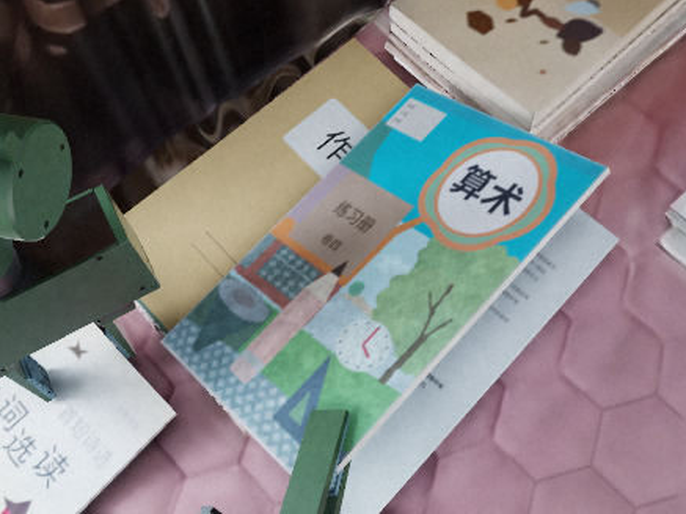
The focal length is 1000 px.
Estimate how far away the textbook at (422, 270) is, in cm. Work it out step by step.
Actual size: about 26.5 cm
Opposite edges: (257, 439), (549, 141)
Size in the image = sqrt((549 - 257)^2 + (439 - 141)^2) = 417 px
Distance from the camera = focal length * actual size / size in the image = 1000 * 26.5 / 417 = 63.5 cm
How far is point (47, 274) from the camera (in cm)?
56.2
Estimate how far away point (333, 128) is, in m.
0.766
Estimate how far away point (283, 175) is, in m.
0.751
